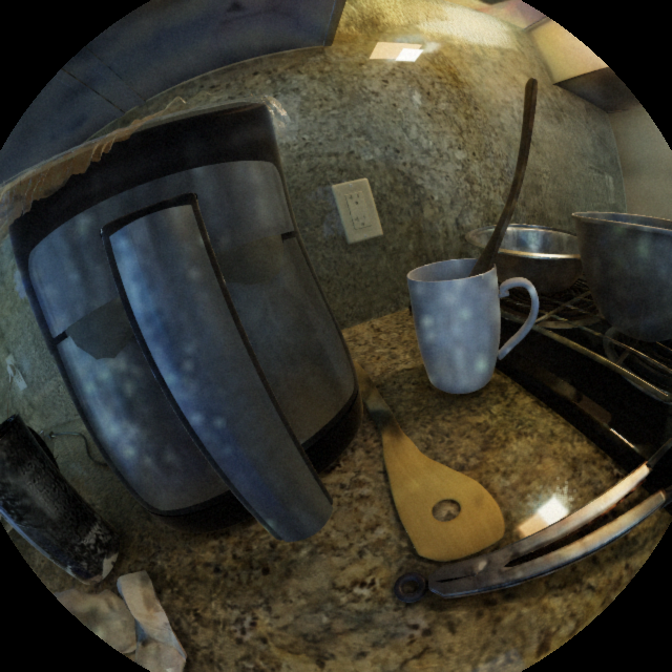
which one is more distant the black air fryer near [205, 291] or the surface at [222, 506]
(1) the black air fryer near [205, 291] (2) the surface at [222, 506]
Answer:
2
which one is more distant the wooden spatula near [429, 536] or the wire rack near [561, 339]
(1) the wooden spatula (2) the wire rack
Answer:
2
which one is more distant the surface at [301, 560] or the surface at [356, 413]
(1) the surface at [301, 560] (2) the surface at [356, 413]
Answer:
2
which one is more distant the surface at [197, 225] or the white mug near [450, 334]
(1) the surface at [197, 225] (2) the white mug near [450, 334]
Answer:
2
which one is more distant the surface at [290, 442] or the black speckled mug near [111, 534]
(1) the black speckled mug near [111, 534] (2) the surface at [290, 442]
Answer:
1
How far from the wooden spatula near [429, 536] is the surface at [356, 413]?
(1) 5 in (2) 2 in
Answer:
1
